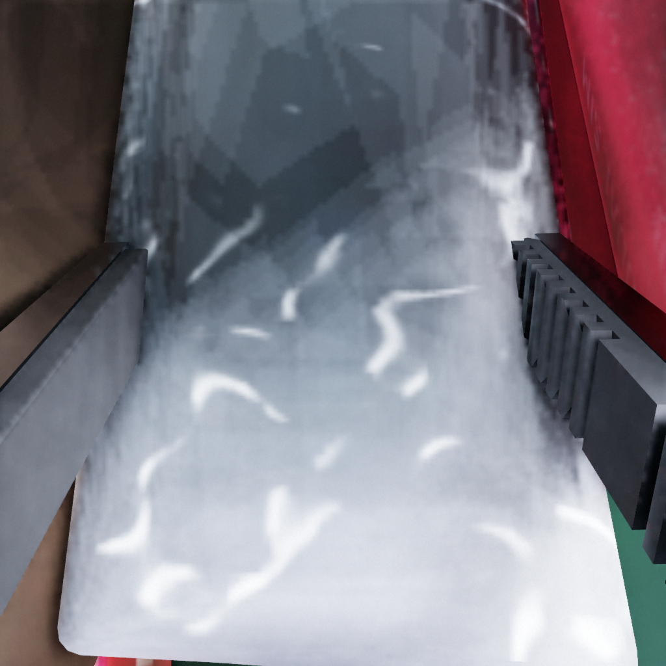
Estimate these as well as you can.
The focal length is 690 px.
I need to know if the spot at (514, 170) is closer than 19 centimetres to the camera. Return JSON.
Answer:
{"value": true}
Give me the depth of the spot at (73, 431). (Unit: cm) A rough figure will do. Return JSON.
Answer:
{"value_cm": 6}
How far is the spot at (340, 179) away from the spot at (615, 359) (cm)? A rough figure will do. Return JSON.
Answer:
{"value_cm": 5}
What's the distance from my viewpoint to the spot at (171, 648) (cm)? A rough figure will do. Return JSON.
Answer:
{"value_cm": 8}
